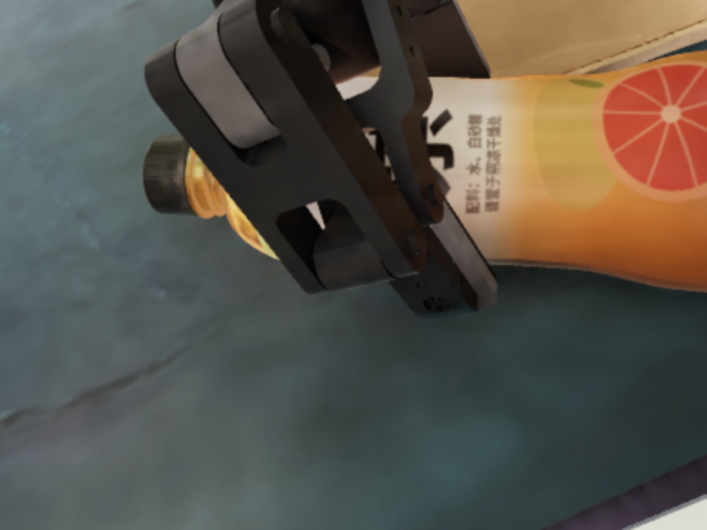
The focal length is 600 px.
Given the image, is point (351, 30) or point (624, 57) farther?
point (624, 57)

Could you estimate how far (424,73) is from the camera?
0.13m

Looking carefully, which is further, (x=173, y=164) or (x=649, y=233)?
(x=173, y=164)

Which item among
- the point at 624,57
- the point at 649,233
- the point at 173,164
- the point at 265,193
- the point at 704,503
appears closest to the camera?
the point at 704,503

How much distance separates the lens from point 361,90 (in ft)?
0.59

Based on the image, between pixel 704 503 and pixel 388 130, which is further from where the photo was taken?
pixel 388 130

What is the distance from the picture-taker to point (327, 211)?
13.5cm

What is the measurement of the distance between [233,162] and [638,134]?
11.0 cm

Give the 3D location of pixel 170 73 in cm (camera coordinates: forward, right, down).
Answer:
(9.2, -3.0, -3.1)

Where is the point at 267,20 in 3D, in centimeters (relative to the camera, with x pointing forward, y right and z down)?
(8.5, -1.3, -3.6)

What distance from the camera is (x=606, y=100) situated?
166 millimetres

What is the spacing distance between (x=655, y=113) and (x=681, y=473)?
0.10 meters

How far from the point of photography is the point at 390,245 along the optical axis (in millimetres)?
109

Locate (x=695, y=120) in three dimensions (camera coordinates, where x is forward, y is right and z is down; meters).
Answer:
(0.156, 0.082, -0.035)

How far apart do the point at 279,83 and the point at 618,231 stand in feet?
0.37

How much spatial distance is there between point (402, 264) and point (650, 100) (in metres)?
0.09

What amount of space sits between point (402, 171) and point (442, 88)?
0.06 meters

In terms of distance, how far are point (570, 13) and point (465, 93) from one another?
13.8cm

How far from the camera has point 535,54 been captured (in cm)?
26.6

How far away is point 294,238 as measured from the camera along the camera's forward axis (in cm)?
11.6

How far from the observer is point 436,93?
6.95 inches

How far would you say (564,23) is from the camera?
0.905ft

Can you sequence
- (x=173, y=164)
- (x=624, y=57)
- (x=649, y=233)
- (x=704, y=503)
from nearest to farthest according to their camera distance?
(x=704, y=503) < (x=649, y=233) < (x=173, y=164) < (x=624, y=57)
